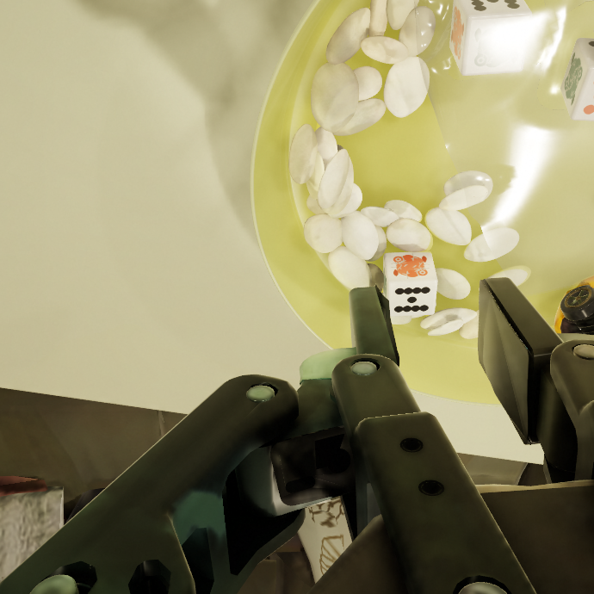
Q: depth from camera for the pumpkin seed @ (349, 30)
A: The depth is 180 millimetres.
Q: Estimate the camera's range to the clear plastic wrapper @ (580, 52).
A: I'd estimate 169 millimetres.
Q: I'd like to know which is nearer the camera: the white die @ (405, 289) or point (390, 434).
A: Point (390, 434) is nearer the lens.
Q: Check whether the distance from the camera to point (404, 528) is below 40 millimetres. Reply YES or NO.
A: NO
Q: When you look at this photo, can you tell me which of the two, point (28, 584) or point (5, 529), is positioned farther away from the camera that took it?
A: Looks like point (5, 529).
